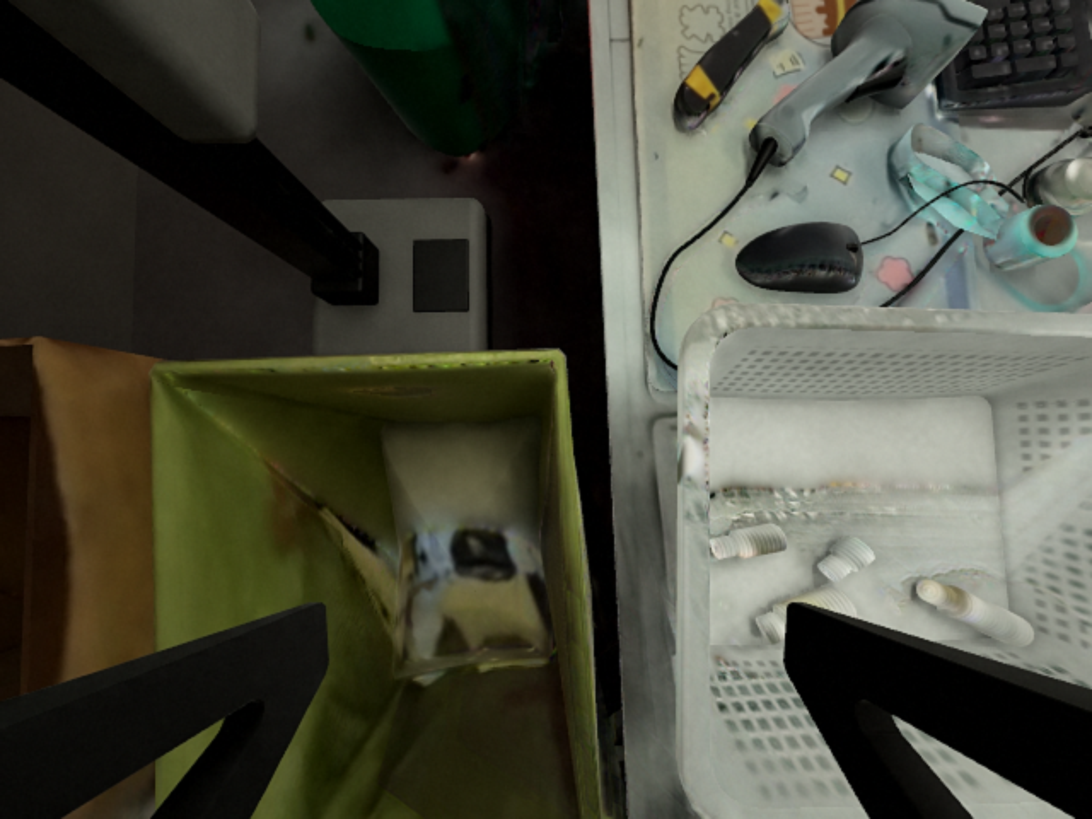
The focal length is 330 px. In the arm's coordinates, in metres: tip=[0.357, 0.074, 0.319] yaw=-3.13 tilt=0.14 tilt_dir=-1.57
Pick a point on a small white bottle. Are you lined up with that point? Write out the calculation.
Small white bottle: pixel (746, 548)
Spot straight below the gripper: (547, 458)
Error right in the picture ≈ 0.169 m
Error up in the picture ≈ -0.062 m
Picture right, in the arm's axes = (cos(yaw), sin(yaw)) = (cos(-3.13), sin(-3.13)) = (-1.000, -0.012)
Picture up, in the arm's axes = (-sin(yaw), cos(yaw)) = (0.012, -1.000)
Move = error right × picture right + error up × picture up = 0.169 × (-1.000, -0.012) + (-0.062) × (0.012, -1.000) = (-0.170, 0.060) m
Goal = tip + move = (0.357, 0.074) + (-0.170, 0.060) = (0.187, 0.134) m
Distance to move = √((-0.170)² + 0.060²) = 0.180 m
Lined up (within 0.02 m)? 0.180 ≥ 0.02, so no
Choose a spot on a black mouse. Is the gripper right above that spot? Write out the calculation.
Black mouse: pixel (816, 256)
Spot straight below the gripper: (547, 458)
Error right in the picture ≈ 0.237 m
Error up in the picture ≈ 0.192 m
Picture right, in the arm's axes = (cos(yaw), sin(yaw)) = (cos(-3.13), sin(-3.13)) = (-1.000, -0.012)
Picture up, in the arm's axes = (-sin(yaw), cos(yaw)) = (0.012, -1.000)
Move = error right × picture right + error up × picture up = 0.237 × (-1.000, -0.012) + 0.192 × (0.012, -1.000) = (-0.235, -0.195) m
Goal = tip + move = (0.357, 0.074) + (-0.235, -0.195) = (0.122, -0.121) m
Distance to move = √((-0.235)² + (-0.195)²) = 0.305 m
Lined up (within 0.02 m)? 0.305 ≥ 0.02, so no
